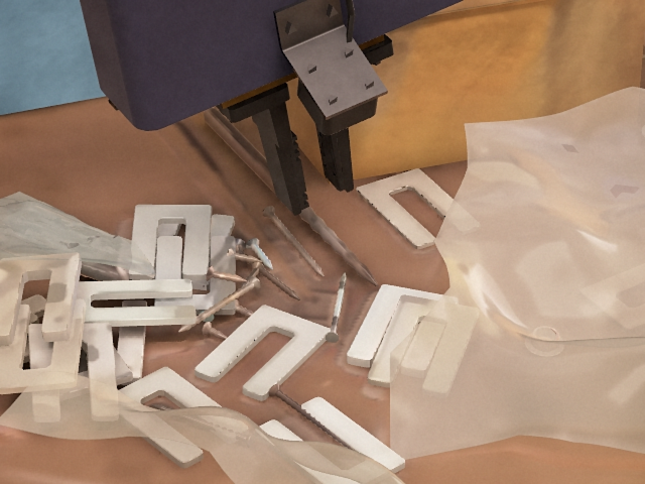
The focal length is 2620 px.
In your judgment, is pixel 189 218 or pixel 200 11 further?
pixel 189 218

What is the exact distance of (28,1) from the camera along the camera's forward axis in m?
2.69

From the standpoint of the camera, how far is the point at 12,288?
1023 mm

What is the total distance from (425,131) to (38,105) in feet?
4.80

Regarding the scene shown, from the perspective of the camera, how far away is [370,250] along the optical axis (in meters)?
1.08

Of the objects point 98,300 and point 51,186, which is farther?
point 51,186

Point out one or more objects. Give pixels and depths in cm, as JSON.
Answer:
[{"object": "white packer", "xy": [224, 353], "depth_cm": 102.0}]

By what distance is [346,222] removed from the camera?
1102mm

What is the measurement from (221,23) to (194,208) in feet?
0.44

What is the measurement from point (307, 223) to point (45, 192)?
0.11 meters

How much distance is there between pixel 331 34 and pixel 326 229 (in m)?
0.11

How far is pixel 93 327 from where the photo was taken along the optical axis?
101.6 cm

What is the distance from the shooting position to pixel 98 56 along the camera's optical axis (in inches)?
39.56

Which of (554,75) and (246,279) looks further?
(554,75)

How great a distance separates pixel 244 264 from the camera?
1.08 meters

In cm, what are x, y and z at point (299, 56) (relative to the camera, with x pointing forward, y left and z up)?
(100.1, 0.9, 7.1)

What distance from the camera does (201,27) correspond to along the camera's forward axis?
98.1cm

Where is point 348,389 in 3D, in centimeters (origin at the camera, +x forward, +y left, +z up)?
(100.7, -1.0, -5.7)
